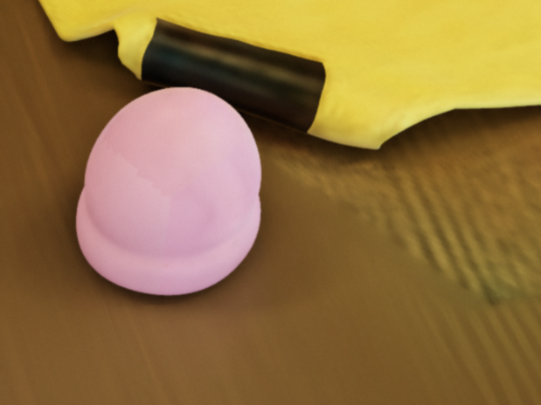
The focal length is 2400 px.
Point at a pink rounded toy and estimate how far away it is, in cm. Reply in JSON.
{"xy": [156, 159], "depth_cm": 53.6}
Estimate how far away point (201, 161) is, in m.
0.536
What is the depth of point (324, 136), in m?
0.584
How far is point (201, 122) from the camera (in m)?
0.539
